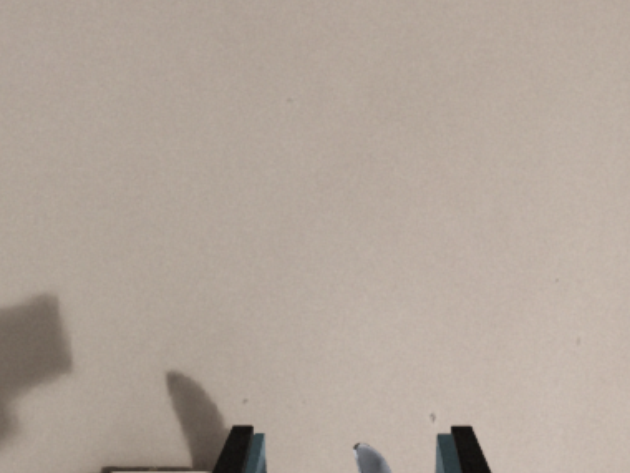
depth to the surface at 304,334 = 34.7 centimeters.
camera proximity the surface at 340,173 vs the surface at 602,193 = The surface at 340,173.
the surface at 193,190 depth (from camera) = 31.3 centimeters.
